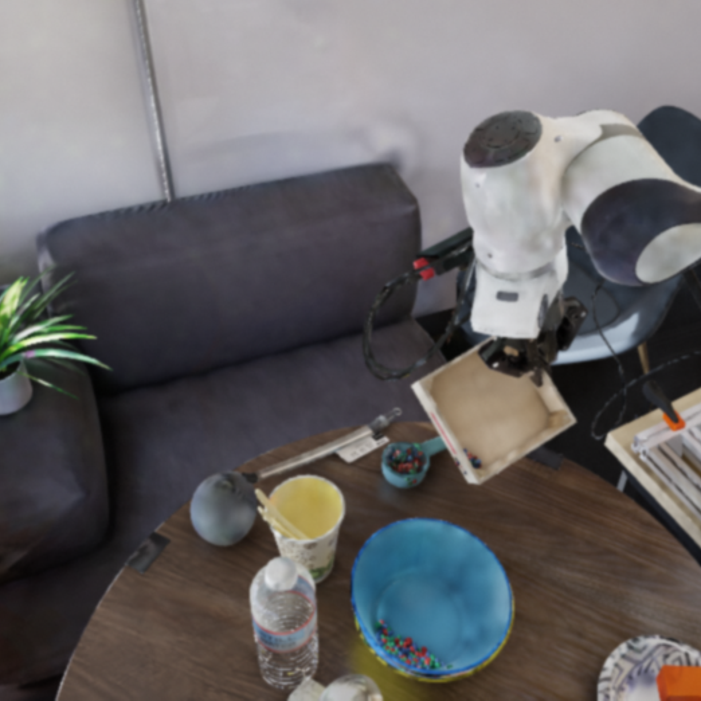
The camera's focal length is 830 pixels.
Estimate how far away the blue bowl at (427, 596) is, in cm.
90.2
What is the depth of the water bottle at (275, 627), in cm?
81.7
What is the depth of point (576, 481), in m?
1.121
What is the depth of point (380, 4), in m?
1.954
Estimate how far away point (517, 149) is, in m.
0.695
